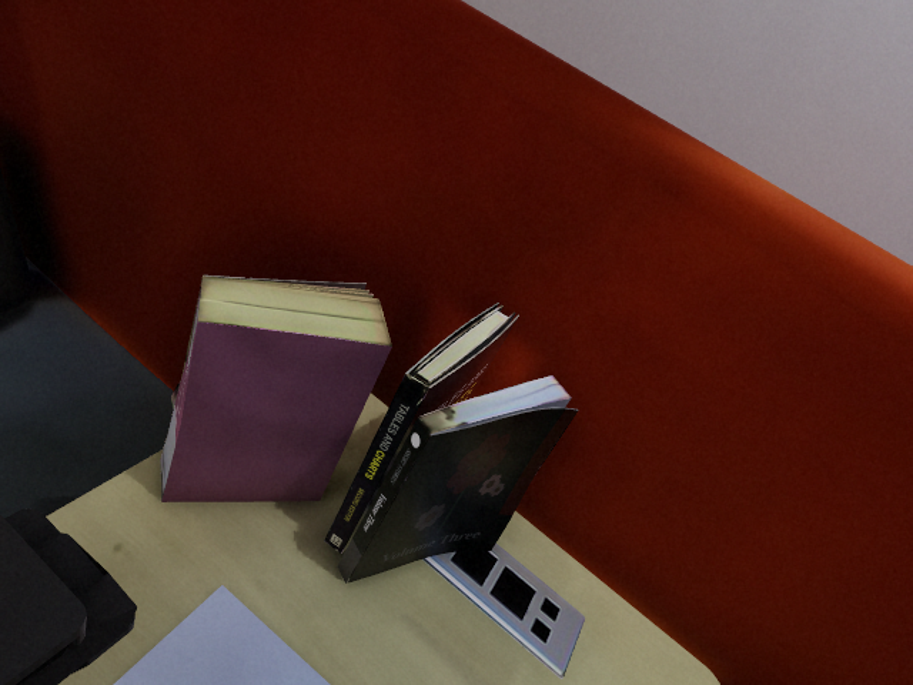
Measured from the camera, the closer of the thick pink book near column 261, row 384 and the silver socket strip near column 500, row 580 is the thick pink book.
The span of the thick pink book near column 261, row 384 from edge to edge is 0.144 m.
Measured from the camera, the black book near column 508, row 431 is 0.400 m away.
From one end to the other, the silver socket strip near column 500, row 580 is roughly 0.133 m.
